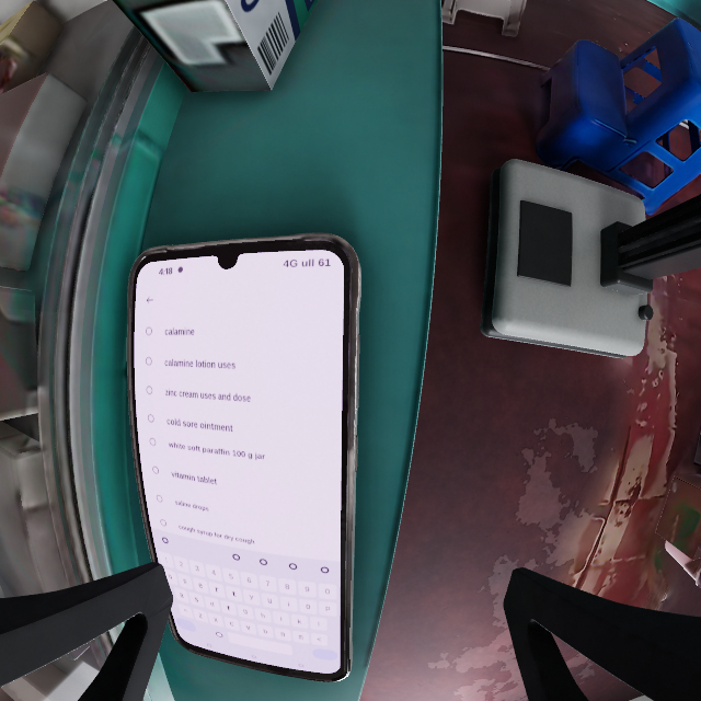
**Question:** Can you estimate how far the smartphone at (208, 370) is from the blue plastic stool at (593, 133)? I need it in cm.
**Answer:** 112.2 cm

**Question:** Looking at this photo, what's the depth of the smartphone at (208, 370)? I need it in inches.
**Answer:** 3.9 in

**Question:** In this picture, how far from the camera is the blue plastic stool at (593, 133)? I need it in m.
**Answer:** 0.705 m

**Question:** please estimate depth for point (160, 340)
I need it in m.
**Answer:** 0.102 m

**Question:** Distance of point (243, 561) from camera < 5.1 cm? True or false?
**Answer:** false

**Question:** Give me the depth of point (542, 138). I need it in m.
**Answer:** 0.880 m

